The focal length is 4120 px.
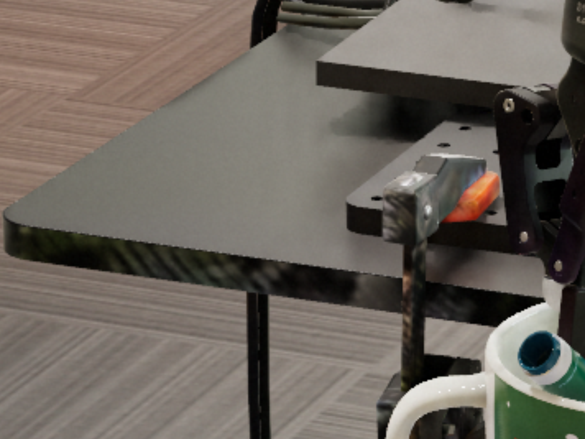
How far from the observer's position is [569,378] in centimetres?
142.0

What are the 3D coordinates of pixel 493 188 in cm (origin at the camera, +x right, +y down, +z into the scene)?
(8.3, -1.3, 170.6)

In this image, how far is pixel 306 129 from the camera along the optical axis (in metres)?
1.849

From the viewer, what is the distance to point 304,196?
5.779 ft

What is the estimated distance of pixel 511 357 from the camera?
1489 mm

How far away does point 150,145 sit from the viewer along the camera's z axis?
1830mm

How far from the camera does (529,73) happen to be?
181.8 cm

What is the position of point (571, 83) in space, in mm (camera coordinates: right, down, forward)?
(98, -48, 1447)

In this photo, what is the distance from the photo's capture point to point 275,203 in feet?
5.754

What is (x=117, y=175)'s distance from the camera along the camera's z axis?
1.792 meters

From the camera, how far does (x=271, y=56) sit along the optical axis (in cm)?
195.4
